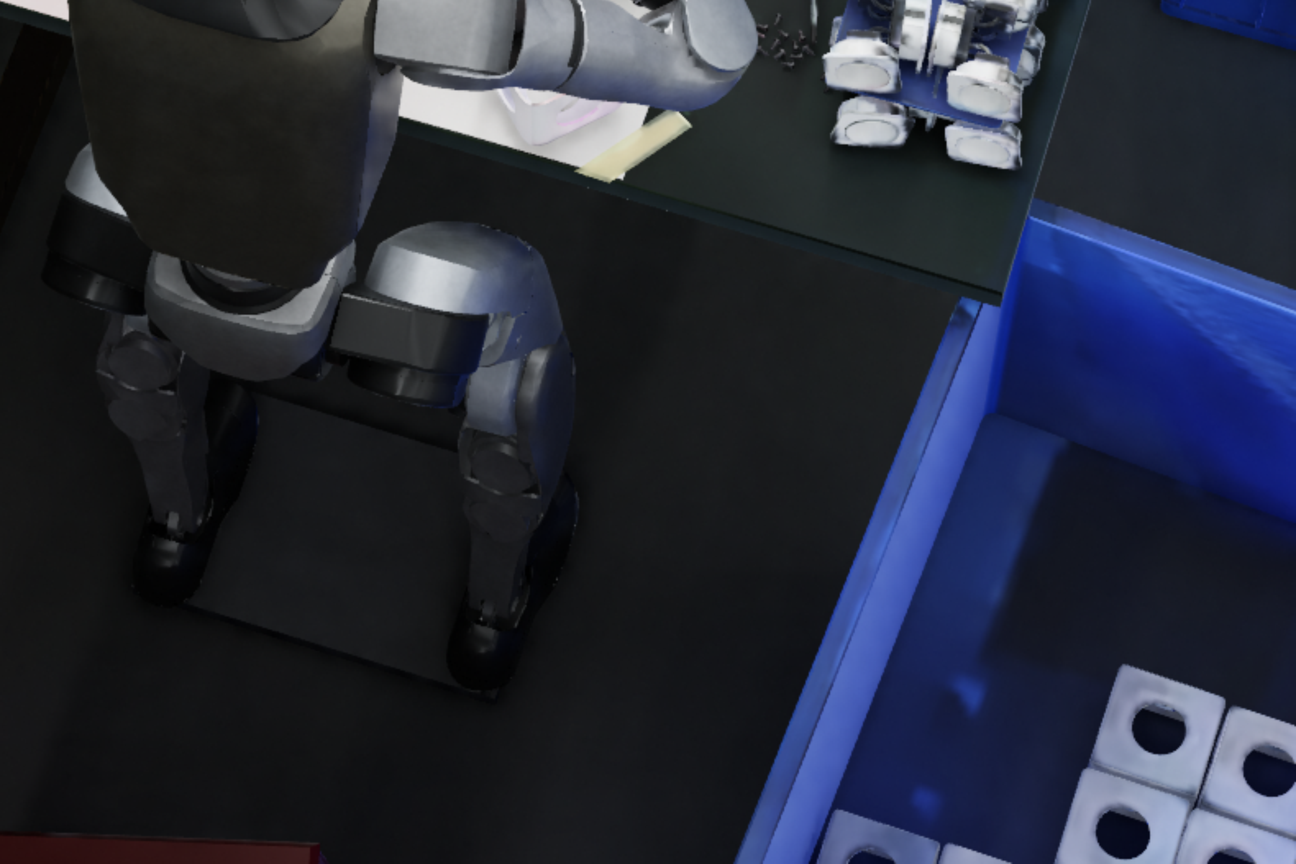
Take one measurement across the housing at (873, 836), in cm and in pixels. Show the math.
True size ≈ 7.1 cm
Opposite edges: (825, 836), (923, 836)
Size in pixels = 923 - 825 = 98 px
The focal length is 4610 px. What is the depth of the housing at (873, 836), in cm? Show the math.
Depth = focal length · true size / size in pixels = 4610 · 7.1 / 98 = 334.0 cm
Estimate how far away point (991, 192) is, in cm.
320.5
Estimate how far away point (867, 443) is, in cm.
392.0
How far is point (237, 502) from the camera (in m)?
3.891
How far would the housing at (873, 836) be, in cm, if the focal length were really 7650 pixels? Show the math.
Depth = focal length · true size / size in pixels = 7650 · 7.1 / 98 = 554.2 cm
